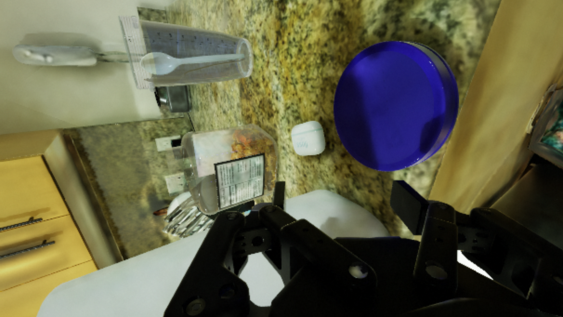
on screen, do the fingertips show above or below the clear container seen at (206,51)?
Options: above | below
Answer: below
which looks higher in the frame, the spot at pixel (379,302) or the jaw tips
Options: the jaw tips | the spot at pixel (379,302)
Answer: the jaw tips
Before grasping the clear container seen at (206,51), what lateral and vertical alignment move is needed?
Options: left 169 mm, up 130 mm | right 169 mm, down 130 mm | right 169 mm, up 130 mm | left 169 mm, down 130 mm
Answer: left 169 mm, up 130 mm
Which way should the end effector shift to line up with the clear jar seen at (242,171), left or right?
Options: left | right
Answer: left
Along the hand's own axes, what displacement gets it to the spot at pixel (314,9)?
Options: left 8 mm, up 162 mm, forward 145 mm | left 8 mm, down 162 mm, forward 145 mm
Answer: left 8 mm, up 162 mm, forward 145 mm
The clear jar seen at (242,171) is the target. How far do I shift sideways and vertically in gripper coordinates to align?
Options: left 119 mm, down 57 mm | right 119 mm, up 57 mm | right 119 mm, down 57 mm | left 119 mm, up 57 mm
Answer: left 119 mm, down 57 mm
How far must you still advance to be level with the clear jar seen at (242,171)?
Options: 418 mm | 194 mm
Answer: 194 mm
